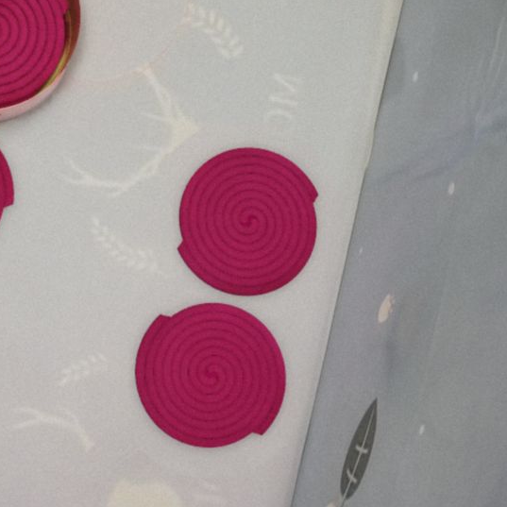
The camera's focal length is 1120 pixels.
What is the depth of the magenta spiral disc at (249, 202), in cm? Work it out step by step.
Physical span ≈ 12.7 cm
Edges: (243, 296), (253, 147)
Span in pixels = √((253 − 243)² + (296 − 147)²) = 149 px
Depth = focal length × physical span ÷ span in pixels = 1120 × 12.7 ÷ 149 = 95.5 cm
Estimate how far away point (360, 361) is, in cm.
86.2
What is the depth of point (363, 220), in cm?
93.6
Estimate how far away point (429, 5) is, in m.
0.91
